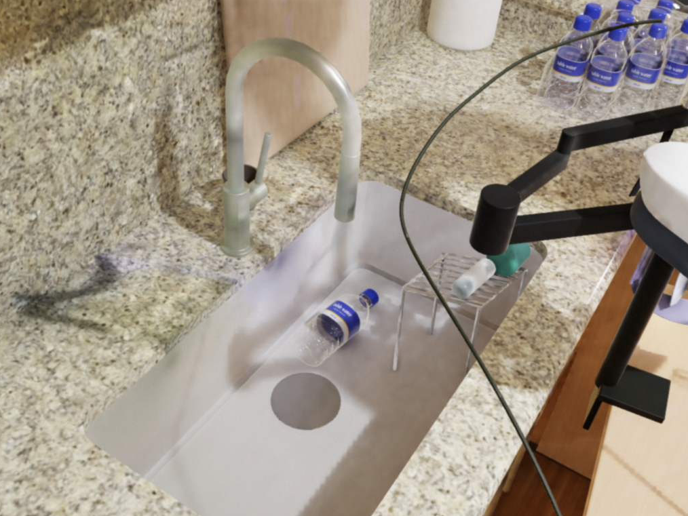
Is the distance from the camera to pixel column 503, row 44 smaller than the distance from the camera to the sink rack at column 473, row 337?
Nope
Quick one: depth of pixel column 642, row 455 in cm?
94.0
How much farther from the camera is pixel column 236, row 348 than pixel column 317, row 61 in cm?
30.7
